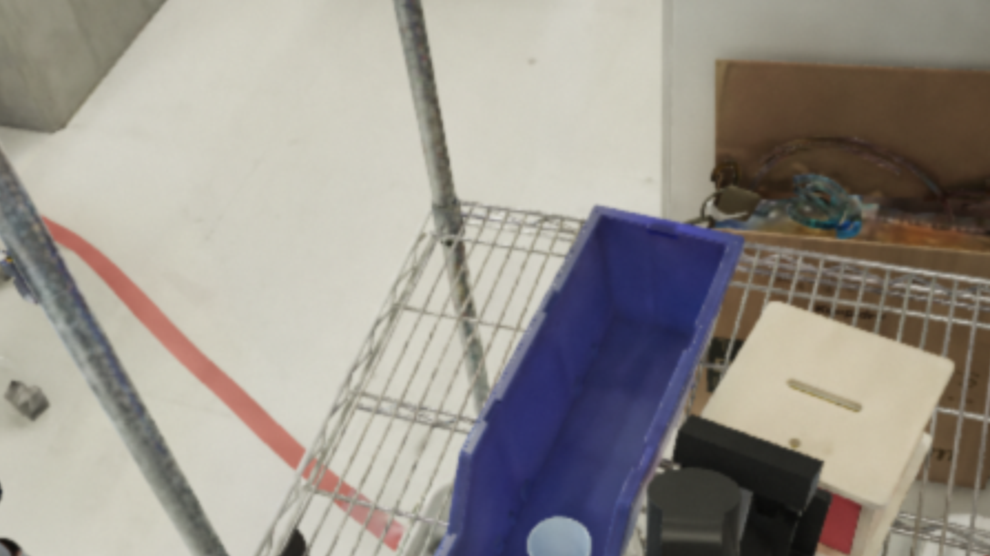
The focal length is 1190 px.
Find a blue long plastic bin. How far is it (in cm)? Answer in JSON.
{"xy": [612, 333], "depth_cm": 113.7}
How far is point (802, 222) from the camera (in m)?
1.706
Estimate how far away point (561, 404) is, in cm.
107.3
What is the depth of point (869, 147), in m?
1.676
